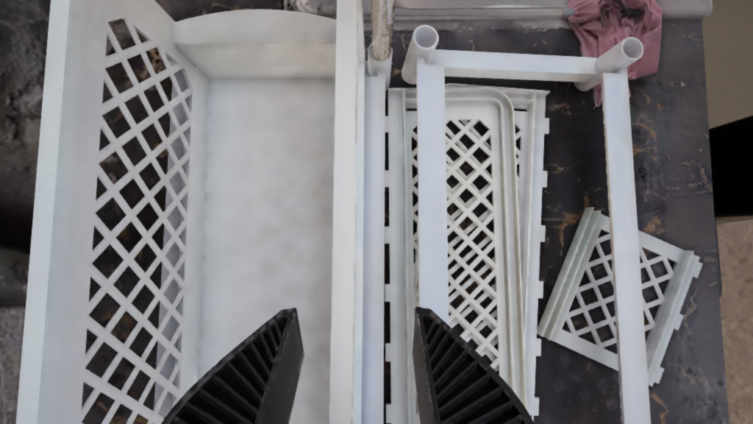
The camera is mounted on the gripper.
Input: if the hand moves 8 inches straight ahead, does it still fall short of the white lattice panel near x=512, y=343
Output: No
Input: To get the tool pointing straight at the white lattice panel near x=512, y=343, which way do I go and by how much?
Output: 4.9 inches right / 5.4 inches down
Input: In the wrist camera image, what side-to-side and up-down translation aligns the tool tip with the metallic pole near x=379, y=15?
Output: 0.3 inches right / 4.1 inches up
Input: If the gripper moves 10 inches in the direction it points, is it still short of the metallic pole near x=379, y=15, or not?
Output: No
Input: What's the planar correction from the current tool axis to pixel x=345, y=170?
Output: 0.3 inches left / 1.6 inches up
